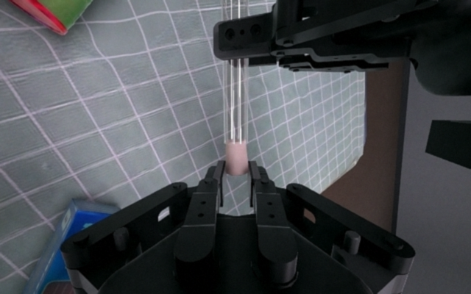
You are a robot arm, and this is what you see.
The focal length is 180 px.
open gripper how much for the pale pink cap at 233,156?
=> about 1.7 centimetres
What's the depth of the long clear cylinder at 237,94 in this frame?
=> about 13.2 centimetres
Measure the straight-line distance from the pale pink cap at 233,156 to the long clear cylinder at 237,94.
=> about 4.6 centimetres
